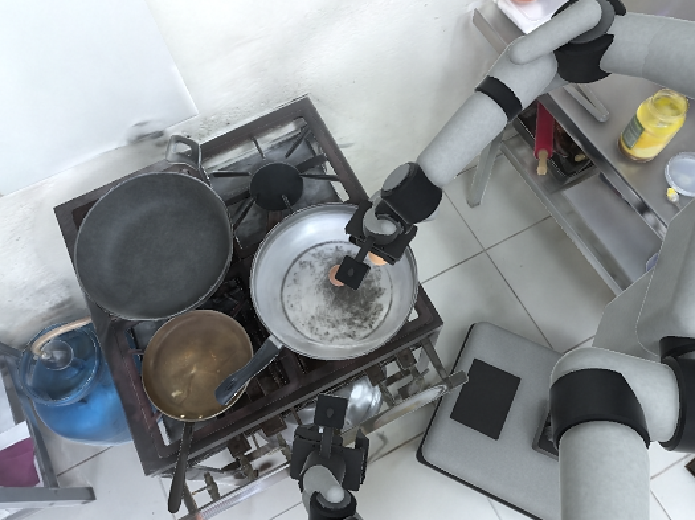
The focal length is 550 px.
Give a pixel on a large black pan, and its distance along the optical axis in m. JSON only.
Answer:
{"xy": [146, 241], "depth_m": 1.204}

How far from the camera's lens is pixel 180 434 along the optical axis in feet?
3.83

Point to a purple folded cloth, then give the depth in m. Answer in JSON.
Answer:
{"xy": [17, 457], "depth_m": 1.575}

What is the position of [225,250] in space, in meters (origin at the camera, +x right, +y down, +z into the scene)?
(-0.259, -0.019, 1.180)

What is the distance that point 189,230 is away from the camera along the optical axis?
3.956 ft

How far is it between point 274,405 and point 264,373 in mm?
145

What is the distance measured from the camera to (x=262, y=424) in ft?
3.62

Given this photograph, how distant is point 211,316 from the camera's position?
1135mm

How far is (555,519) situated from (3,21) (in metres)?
1.69

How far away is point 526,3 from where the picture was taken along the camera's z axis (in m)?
1.26

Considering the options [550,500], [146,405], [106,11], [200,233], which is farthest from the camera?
[550,500]

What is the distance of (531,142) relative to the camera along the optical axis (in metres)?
1.70

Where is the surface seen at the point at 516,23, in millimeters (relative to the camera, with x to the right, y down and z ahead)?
(394, -550, 1300)

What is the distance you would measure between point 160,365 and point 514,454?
40.50 inches

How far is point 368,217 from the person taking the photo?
81.2cm

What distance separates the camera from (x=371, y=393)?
1.53m

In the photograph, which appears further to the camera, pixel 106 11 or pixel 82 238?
pixel 82 238

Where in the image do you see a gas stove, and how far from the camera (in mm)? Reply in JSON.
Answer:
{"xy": [261, 416], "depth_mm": 1067}

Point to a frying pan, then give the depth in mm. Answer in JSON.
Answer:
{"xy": [196, 342], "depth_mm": 1126}

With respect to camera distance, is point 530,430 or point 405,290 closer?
point 405,290

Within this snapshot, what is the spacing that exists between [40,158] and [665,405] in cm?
119.1
